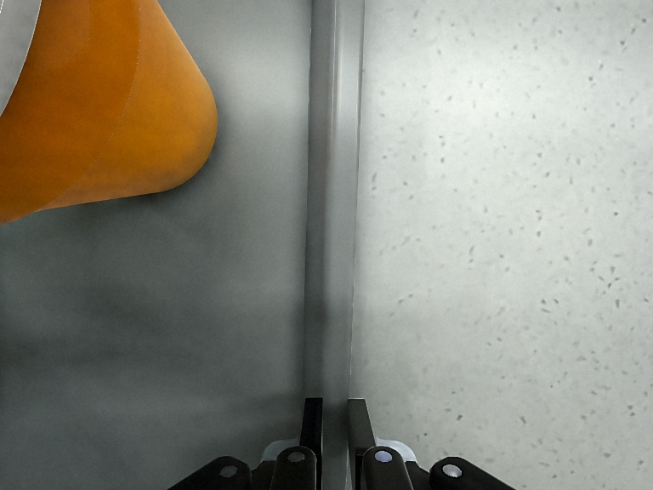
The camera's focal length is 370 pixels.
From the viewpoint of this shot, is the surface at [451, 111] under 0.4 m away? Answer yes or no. yes
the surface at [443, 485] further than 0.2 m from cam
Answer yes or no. no
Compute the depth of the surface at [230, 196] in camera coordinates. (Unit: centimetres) 15.6 cm
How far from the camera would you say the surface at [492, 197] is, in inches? 6.3 in
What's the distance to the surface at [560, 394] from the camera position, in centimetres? 17.0 cm
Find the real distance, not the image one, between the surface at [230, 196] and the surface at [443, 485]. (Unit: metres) 0.125 m
